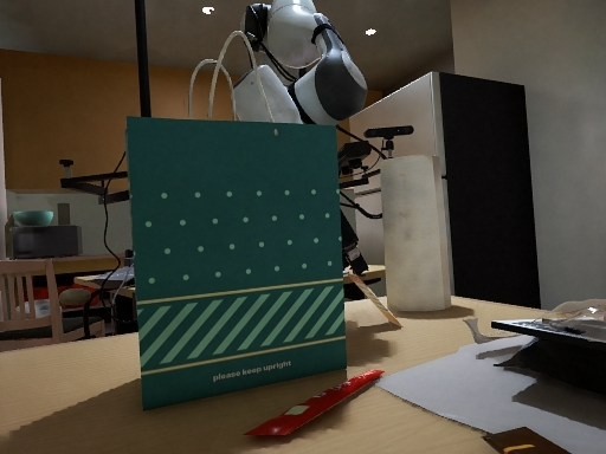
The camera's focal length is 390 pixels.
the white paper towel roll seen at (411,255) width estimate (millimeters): 115
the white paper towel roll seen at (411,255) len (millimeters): 281
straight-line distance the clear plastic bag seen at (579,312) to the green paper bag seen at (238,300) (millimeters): 297
